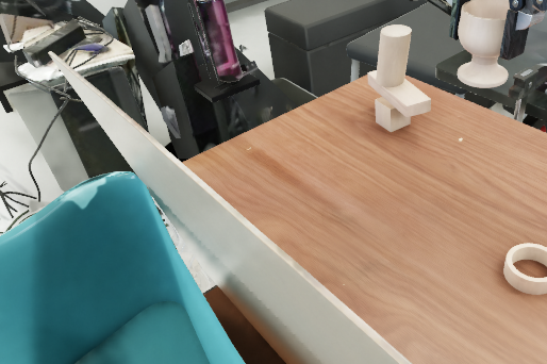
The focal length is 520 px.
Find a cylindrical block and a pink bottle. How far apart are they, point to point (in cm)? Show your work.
Cylindrical block: pixel (394, 55), depth: about 52.9 cm
Pink bottle: pixel (217, 22), depth: about 126.5 cm
Difference in the image plane: about 46.1 cm
Depth difference = 126.5 - 52.9 = 73.6 cm
Straight-line distance = sqrt(difference in the image plane^2 + depth difference^2) = sqrt(46.1^2 + 73.6^2) = 86.8 cm
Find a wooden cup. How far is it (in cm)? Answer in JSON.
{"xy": [483, 19], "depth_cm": 38.3}
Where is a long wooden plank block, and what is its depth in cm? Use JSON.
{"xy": [408, 100], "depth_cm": 53.5}
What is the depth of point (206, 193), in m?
0.25
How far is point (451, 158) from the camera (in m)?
0.53
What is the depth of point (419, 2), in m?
2.24
